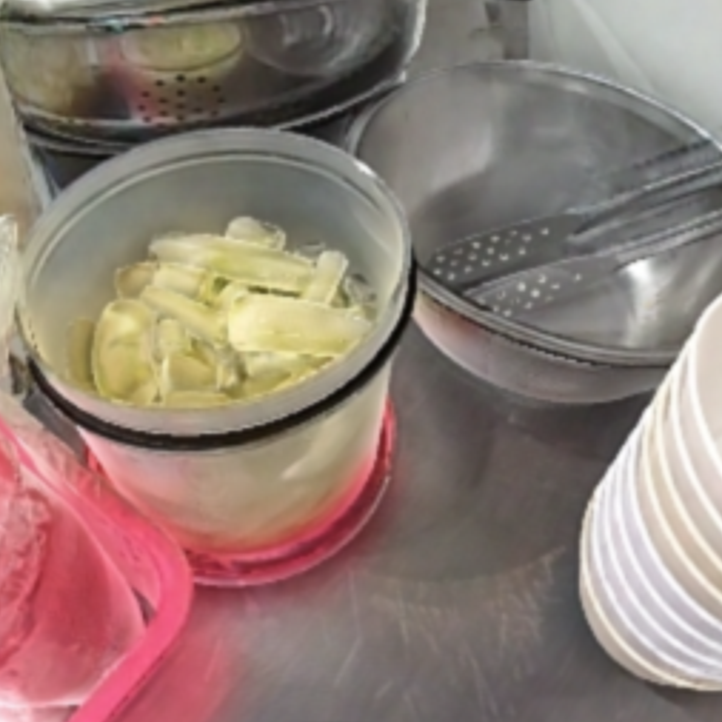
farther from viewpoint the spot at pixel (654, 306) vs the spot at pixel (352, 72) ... spot at pixel (654, 306)
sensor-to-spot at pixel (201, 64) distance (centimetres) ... 25.2
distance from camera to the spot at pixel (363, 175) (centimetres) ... 23.7
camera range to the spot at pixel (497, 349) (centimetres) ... 26.1
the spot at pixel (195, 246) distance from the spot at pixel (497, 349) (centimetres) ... 11.4
